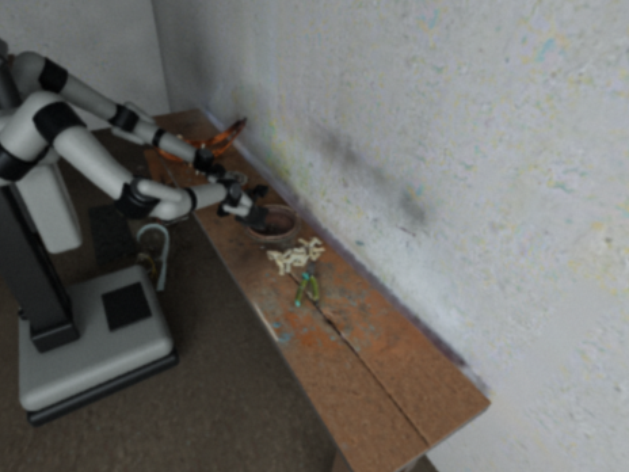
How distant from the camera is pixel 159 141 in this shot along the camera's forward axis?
1.180 meters

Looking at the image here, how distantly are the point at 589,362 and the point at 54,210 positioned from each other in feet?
4.110

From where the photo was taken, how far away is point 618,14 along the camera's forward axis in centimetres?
52.8

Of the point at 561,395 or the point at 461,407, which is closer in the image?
the point at 561,395

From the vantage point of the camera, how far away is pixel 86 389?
1215mm

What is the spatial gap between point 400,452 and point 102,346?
3.314 ft

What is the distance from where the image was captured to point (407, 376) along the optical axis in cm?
92.7

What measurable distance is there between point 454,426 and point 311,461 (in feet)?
1.906

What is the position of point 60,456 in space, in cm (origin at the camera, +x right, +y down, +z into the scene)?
(-81.0, 69.5, 115.7)

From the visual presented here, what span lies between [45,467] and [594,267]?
153.1cm

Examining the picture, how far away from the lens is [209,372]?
1.423 meters

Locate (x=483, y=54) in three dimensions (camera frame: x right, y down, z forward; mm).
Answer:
(305, -333, 700)

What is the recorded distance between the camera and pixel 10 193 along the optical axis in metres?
0.917

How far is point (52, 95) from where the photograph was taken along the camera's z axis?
2.451 feet

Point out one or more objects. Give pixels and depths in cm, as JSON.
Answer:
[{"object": "dark grey mat", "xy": [103, 217], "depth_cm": 207.6}]

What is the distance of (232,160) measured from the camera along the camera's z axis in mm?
1685

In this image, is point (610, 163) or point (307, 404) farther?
point (307, 404)

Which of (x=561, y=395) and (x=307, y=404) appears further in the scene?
(x=307, y=404)
